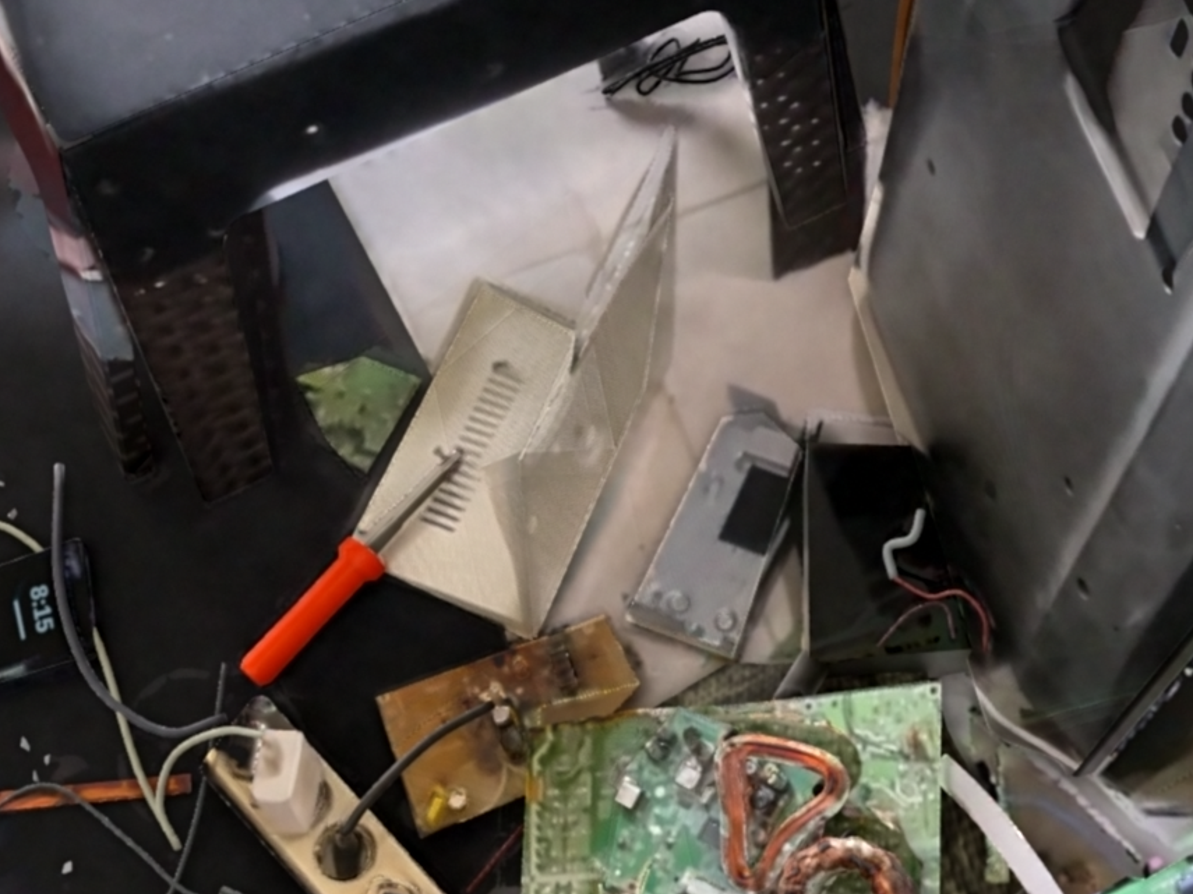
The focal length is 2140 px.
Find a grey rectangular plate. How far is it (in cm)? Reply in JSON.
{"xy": [719, 508], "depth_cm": 153.7}
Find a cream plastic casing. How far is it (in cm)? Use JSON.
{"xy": [511, 466], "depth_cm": 154.3}
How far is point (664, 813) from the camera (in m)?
1.295
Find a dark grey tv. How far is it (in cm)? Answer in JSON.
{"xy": [1119, 45], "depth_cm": 105.7}
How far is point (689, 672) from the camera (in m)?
1.504
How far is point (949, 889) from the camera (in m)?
1.411
